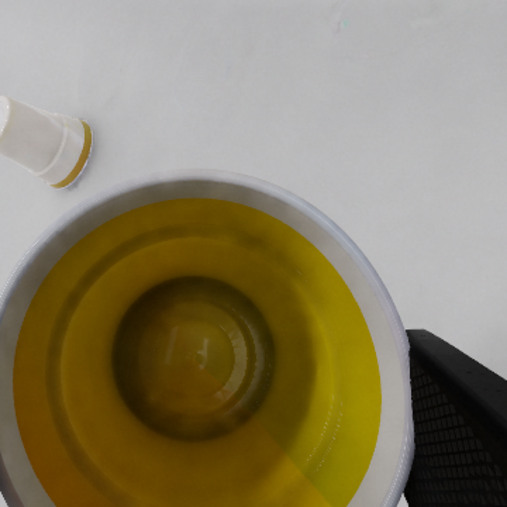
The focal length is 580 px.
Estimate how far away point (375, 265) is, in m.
0.326
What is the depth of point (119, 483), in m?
0.122
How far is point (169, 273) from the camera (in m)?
0.167
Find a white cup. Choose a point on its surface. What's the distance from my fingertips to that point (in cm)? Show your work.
Where the fingertips would meet: at (199, 377), depth ≈ 10.7 cm
White cup: at (57, 164), depth ≈ 52.0 cm
Ahead = object depth − fingertip depth = 52.0 − 10.7 = 41.3 cm
Right of the fingertips ≈ -12.0 cm
Down from the fingertips ≈ -10.3 cm
Distance = √(ahead² + right² + down²) = √(41.3² + (-12.0)² + (-10.3)²) = 44.2 cm
